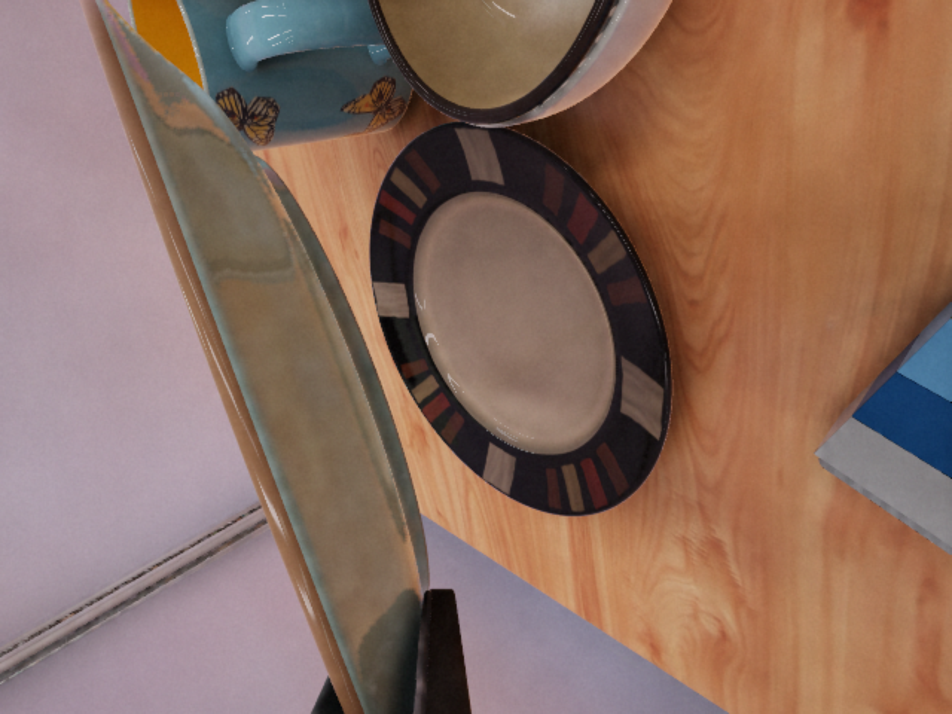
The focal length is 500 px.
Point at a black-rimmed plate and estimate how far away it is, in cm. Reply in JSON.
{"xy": [499, 275], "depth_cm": 28.2}
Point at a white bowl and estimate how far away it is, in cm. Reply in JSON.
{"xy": [628, 30], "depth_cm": 13.3}
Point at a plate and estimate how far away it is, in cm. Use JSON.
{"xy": [293, 359], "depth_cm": 6.6}
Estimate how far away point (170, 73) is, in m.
0.08
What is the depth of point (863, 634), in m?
0.21
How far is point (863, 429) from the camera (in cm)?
15.2
